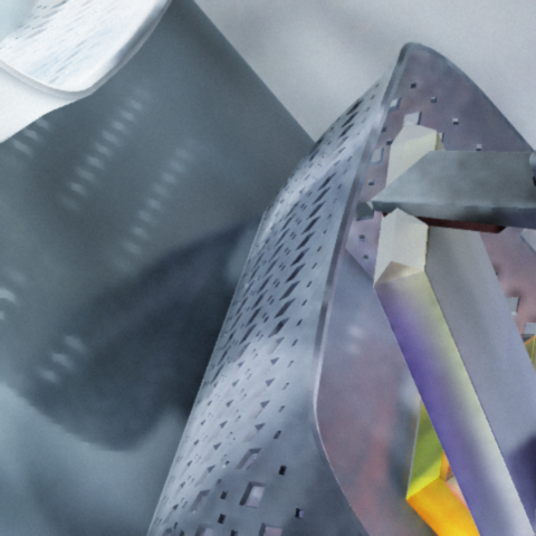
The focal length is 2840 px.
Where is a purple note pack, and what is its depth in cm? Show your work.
Position in the image: (441, 266)
Endpoints: (407, 213), (535, 526)
Size in pixels = √((535 - 407)² + (526 - 213)²) = 338 px
True size ≈ 8.9 cm
Depth = focal length × true size / size in pixels = 2840 × 8.9 / 338 = 74.8 cm
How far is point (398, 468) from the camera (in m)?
0.88
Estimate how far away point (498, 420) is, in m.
0.73
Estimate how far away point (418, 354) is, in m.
0.70
